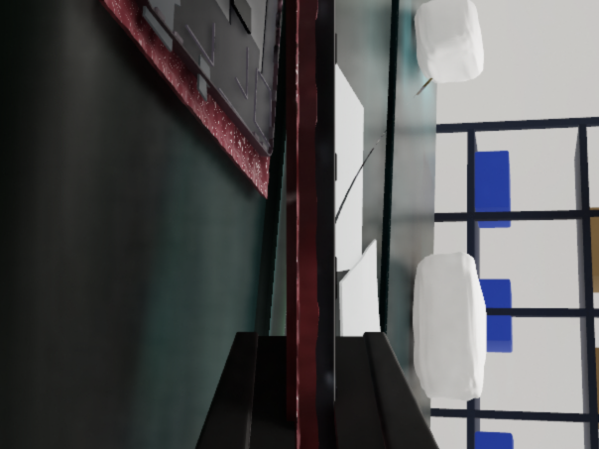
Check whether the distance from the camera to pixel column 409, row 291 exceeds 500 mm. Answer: Yes.
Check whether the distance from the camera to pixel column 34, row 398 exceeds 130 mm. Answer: Yes.
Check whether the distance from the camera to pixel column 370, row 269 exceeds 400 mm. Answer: Yes.
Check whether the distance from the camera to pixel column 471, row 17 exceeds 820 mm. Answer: Yes.
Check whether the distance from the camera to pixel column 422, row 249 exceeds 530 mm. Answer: Yes.
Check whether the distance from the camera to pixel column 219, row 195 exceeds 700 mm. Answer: No.
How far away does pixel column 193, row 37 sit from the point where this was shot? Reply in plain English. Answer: 359 mm or so.
